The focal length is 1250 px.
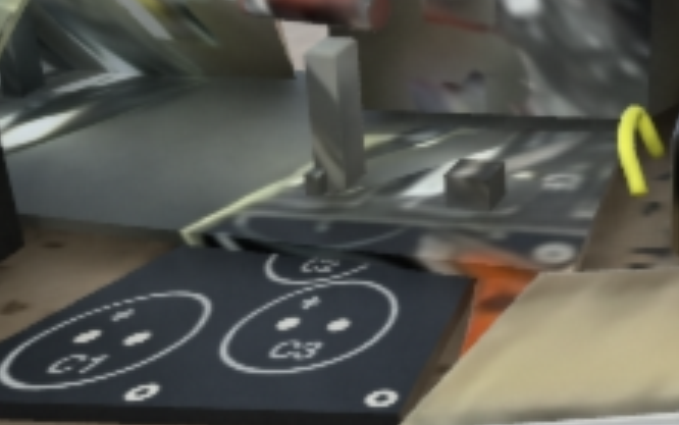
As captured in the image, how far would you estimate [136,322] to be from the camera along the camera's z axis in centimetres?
19.2

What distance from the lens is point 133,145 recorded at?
0.26 metres

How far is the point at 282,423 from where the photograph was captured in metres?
0.17

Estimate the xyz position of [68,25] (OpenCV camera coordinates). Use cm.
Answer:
(-6.3, -4.3, 29.3)

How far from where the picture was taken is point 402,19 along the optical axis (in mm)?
244

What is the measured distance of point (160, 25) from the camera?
0.28 metres

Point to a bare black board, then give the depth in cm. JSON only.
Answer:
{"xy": [227, 350], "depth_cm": 18.1}

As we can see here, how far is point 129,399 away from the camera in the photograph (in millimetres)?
171

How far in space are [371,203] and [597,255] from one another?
4.0 centimetres

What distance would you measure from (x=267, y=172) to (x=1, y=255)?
0.05 m

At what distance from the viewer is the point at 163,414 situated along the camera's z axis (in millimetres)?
169

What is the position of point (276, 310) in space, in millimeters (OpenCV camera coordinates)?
(-10, 15, 191)

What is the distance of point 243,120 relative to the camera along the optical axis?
0.26 meters

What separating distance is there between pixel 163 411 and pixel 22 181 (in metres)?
0.09
